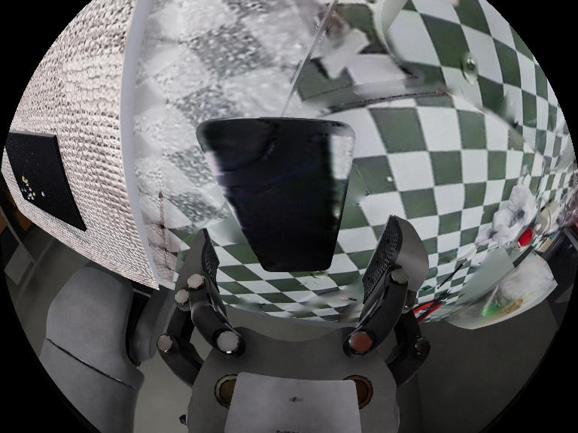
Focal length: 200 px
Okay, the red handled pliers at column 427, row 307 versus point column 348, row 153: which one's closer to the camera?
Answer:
point column 348, row 153
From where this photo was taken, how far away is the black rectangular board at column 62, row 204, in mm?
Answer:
111 millimeters
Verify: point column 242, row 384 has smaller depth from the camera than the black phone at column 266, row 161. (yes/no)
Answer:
yes
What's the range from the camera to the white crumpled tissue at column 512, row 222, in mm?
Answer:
122 millimeters
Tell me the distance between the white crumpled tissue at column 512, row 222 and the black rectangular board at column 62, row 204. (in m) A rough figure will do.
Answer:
0.48 meters
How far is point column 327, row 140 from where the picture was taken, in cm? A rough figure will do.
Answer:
10 centimeters
